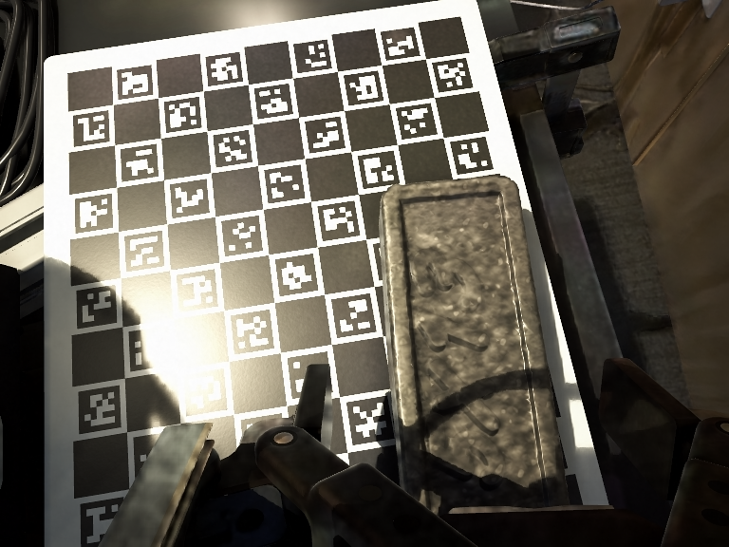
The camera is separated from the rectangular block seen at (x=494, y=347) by 17.7 centimeters.
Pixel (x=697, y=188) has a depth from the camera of 80.5 centimeters.
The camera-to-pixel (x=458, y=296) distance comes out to 18.2 centimeters.
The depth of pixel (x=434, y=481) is 16.6 centimeters.
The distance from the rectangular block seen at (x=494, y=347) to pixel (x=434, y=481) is 4.7 centimeters.
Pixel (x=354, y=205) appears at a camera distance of 22.1 centimeters.
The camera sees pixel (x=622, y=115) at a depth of 105.8 centimeters.
